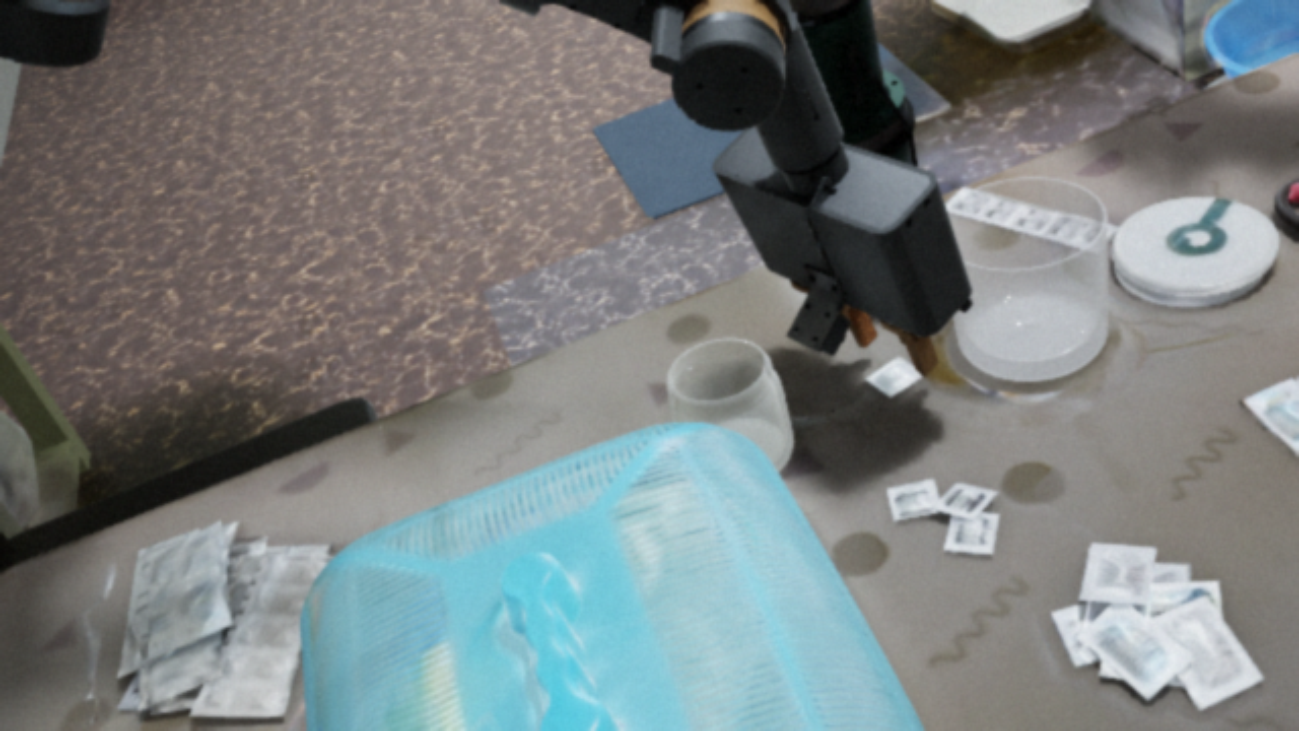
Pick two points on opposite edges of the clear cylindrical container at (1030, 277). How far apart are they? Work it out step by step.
Actual size ~ 12.9 cm
Edges: (1024, 176), (1038, 381)
Apparent size = sqrt((1038 - 1024)**2 + (381 - 176)**2) = 205 px
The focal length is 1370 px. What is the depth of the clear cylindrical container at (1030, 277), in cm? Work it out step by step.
Distance = focal length * actual size / apparent size = 1370 * 12.9 / 205 = 86.2 cm
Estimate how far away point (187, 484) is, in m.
1.43
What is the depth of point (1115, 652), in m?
0.67
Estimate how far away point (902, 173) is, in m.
0.73
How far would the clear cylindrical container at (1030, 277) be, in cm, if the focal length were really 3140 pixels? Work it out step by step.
Distance = focal length * actual size / apparent size = 3140 * 12.9 / 205 = 197.6 cm
